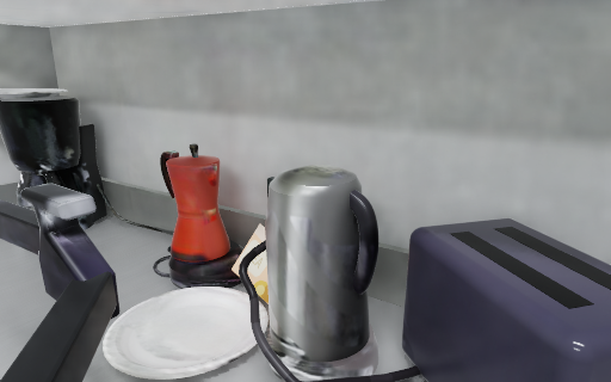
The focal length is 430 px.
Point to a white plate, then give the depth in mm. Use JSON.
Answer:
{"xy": [198, 343], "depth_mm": 638}

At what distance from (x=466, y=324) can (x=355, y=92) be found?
16.00 inches

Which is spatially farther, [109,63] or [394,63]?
[109,63]

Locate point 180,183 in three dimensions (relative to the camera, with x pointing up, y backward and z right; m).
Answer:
(0.014, -0.774, -0.224)

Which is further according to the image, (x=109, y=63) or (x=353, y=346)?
(x=109, y=63)

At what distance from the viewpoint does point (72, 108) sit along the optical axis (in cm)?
100.4

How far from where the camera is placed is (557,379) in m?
0.346

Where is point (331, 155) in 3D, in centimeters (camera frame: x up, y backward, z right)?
(6.3, -76.7, 4.6)

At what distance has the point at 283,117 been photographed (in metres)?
0.804

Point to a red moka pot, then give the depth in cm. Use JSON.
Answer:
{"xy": [193, 226], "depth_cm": 79.7}

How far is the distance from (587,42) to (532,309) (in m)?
0.355

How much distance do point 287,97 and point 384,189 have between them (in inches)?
9.67

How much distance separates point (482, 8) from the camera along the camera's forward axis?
58.3cm

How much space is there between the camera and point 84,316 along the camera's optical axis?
217mm

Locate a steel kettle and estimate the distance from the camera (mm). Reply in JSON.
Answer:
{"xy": [313, 217], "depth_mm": 512}

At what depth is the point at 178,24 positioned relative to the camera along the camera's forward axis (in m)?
0.895

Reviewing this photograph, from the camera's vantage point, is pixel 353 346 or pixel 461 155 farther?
pixel 461 155

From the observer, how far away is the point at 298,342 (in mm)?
550

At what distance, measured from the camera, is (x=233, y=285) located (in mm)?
803

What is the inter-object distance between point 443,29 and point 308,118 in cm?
26.8
